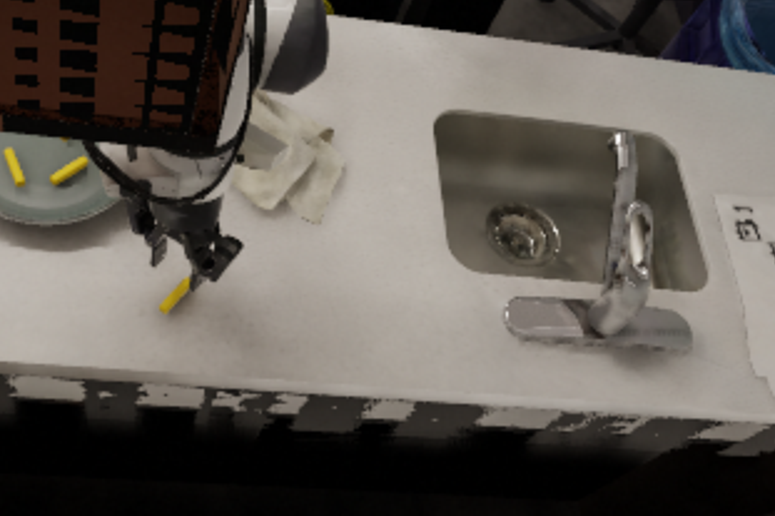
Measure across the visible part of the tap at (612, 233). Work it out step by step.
Actual span ≈ 25.3 cm
Edges: (606, 333), (620, 129)
Span in pixels = sqrt((620 - 606)^2 + (333 - 129)^2) = 204 px
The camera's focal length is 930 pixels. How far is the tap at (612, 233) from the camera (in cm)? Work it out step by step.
Distance from the camera = focal length * actual span / span in pixels = 930 * 25.3 / 204 = 115.3 cm
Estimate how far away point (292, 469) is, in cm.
178.5
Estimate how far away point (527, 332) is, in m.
1.145
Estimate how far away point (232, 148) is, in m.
0.869
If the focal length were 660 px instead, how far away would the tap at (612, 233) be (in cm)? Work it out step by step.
Distance from the camera = focal length * actual span / span in pixels = 660 * 25.3 / 204 = 81.9 cm
